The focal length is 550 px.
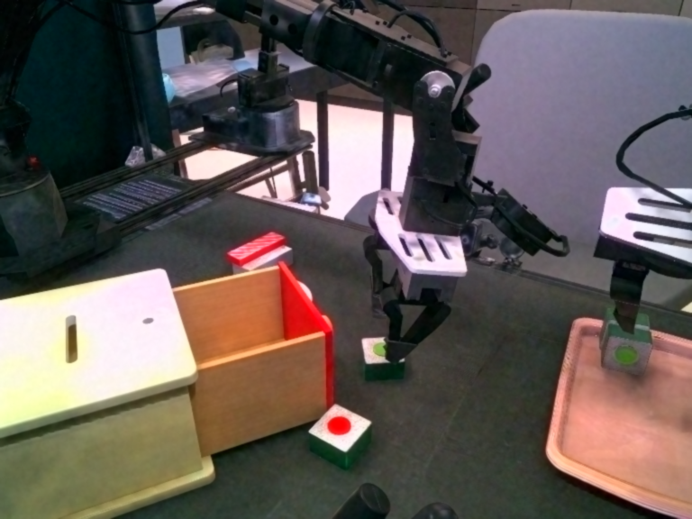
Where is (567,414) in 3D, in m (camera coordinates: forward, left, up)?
(0.470, -0.190, -0.133)

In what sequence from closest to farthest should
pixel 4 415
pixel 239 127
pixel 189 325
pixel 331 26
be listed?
pixel 4 415, pixel 331 26, pixel 189 325, pixel 239 127

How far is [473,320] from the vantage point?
59.4cm

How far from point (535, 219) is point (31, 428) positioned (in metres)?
0.377

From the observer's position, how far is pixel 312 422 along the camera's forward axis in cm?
46.7

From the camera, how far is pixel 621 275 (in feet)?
1.207

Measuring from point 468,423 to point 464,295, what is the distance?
201 mm

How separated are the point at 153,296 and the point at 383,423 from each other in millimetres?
217

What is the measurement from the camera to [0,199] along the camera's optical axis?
0.600 meters

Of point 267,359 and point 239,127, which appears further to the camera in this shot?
point 239,127

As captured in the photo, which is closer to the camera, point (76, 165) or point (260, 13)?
point (260, 13)

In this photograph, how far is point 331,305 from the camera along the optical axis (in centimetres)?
61.8

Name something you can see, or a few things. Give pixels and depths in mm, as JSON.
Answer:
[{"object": "green-white block", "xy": [626, 356], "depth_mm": 506}]

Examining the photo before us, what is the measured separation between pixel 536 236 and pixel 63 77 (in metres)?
0.763

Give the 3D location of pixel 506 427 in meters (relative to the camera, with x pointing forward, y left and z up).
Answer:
(0.461, -0.135, -0.141)

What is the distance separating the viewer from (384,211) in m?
0.471

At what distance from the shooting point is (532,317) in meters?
0.598

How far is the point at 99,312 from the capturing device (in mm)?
419
